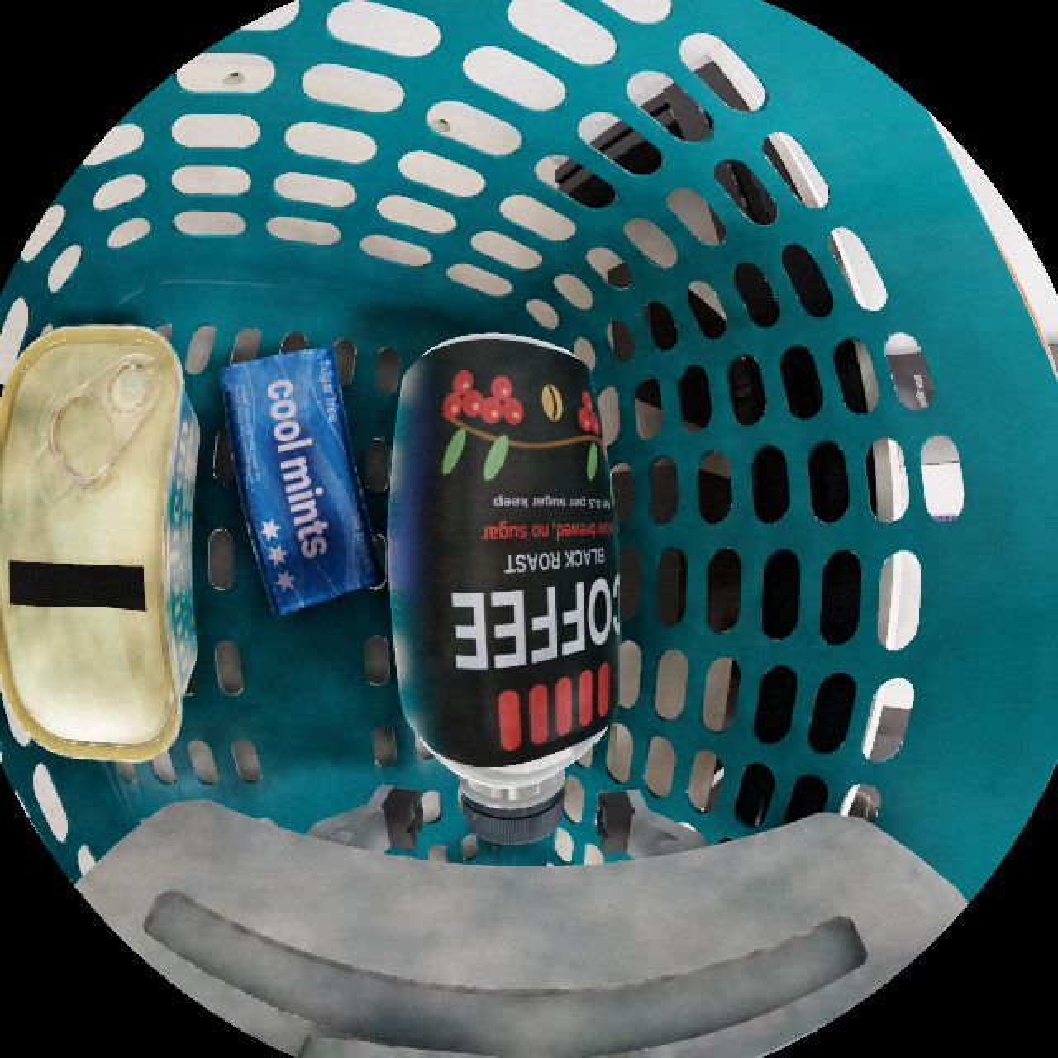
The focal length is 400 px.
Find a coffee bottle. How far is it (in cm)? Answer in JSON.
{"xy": [533, 496], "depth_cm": 9.5}
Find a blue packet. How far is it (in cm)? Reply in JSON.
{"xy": [296, 395], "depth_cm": 10.3}
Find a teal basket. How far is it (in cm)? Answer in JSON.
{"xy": [352, 293], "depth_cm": 12.4}
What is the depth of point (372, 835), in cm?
9.5
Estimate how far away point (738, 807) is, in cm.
10.5
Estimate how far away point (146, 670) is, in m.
0.055
